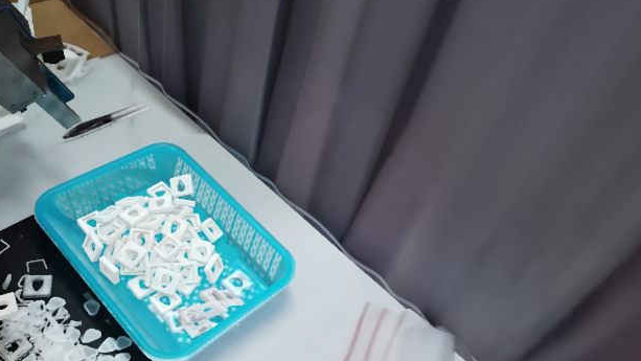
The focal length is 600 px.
**Estimate how far from the lens the spot at pixel (x=184, y=171) is.
A: 0.440 m
B: 0.839 m**
B: 0.839 m

**The spot at pixel (x=73, y=58) is how far from the camera?
A: 1.007 m
B: 0.220 m
C: 0.471 m**
A: 1.007 m

**Taking depth into account, what's the distance between the spot at pixel (x=255, y=226) and the spot at pixel (x=30, y=249)?
A: 1.214 m
B: 0.283 m
C: 0.586 m**
B: 0.283 m

**Find the distance between the spot at pixel (x=37, y=272) and the camera.
A: 0.397 m
B: 0.733 m**
B: 0.733 m

**Give the depth of the spot at pixel (x=30, y=249) relative to the camera.
A: 0.213 m
B: 0.400 m
C: 0.753 m
D: 1.417 m**
C: 0.753 m

**2 m: is the spot at pixel (x=2, y=279) farther than that from the camera?
A: Yes
B: No**
B: No

